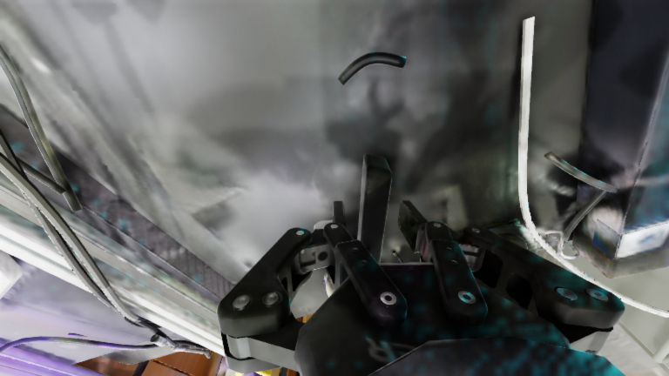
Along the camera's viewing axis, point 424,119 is one hundred forty-seven millimetres out.
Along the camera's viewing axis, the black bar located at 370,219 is one hundred sixty-three millimetres out.
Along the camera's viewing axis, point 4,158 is ninety-nine millimetres out.
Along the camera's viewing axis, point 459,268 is eighty-six millimetres out.
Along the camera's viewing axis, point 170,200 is one hundred seventy-eight millimetres out.
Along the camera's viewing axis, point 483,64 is one hundred thirty millimetres out.
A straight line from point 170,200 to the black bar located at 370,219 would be one hundred fifty-six millimetres long.
